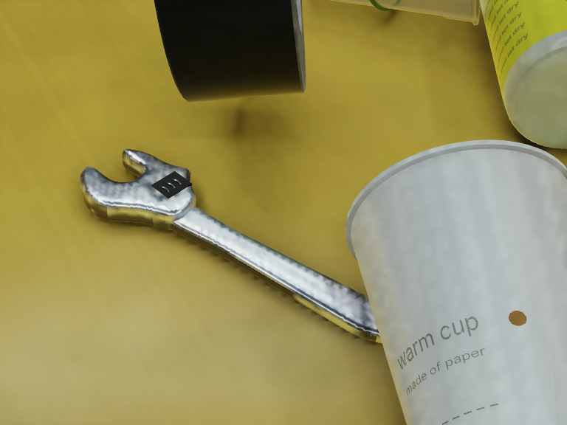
Between point 156,212 and point 365,133, the one that comes first in depth is point 156,212.
The distance separating point 153,261 and the silver wrench at 105,198 is roughly 34mm.
In this image, the depth of the silver wrench at 105,198 is roughly 377mm.
Looking through the camera, point 224,218 is about 390mm away.
The depth of point 153,261 is 369mm.
